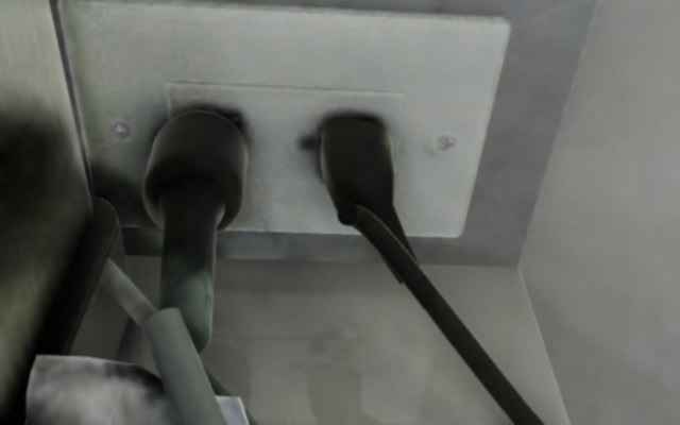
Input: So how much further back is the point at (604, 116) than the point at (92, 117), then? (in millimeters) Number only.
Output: 31
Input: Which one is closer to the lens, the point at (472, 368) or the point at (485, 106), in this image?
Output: point at (472, 368)
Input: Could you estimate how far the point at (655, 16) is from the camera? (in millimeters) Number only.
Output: 210
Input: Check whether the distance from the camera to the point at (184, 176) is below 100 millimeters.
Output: no
